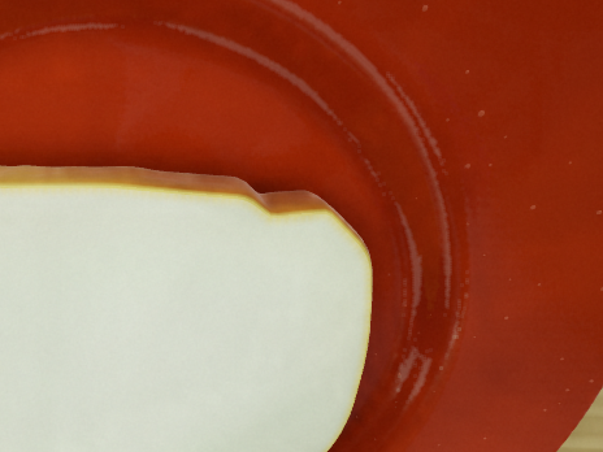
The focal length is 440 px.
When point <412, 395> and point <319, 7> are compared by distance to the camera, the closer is point <319, 7>.
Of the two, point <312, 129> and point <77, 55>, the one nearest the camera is point <77, 55>.
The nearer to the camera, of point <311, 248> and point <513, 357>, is point <311, 248>.
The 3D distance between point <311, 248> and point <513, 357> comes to 0.07 m.
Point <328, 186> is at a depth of 0.12 m.
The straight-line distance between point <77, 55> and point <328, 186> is 0.07 m.
